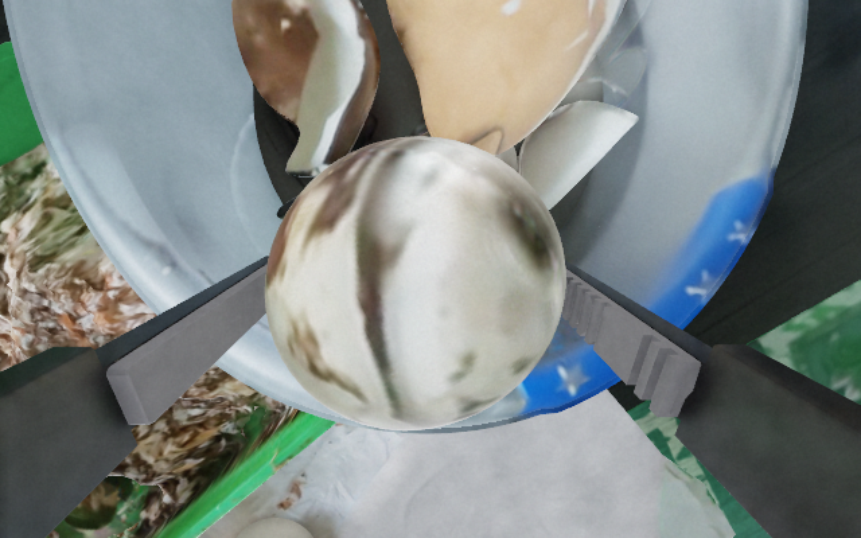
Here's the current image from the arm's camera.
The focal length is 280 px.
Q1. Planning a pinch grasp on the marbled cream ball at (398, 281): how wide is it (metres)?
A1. 0.068 m.

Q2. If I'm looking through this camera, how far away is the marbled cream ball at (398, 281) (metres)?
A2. 0.051 m.

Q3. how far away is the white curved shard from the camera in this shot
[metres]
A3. 0.196 m.

